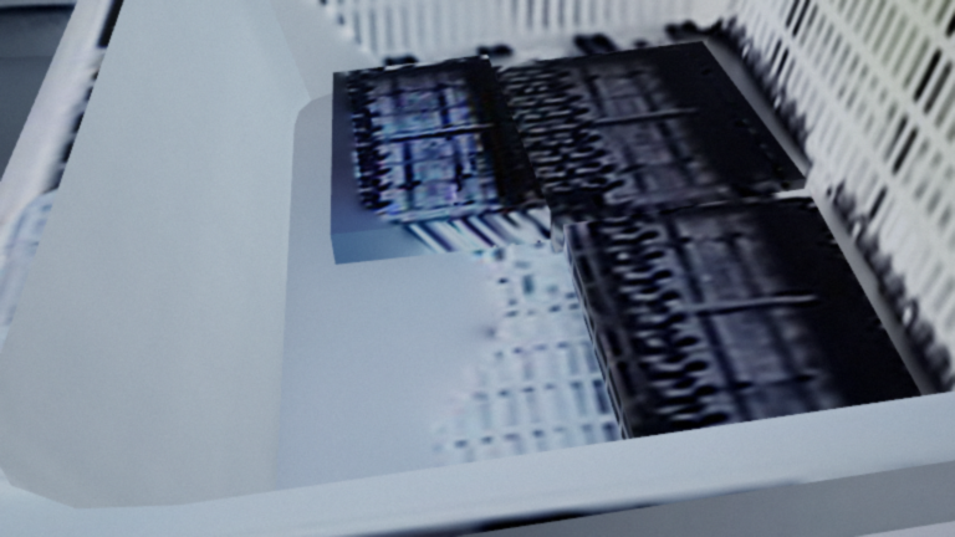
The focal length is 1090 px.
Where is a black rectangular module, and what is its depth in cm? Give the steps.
Position in the image: (417, 124)
Edge pixels: (330, 168), (524, 147)
Size in pixels = √((524 - 330)² + (168 - 147)²) = 195 px
Physical size ≈ 8.0 cm
Distance = focal length · physical size / size in pixels = 1090 · 8.0 / 195 = 44.7 cm
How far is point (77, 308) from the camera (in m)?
0.251
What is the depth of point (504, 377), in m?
0.366
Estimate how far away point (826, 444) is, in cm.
18.6
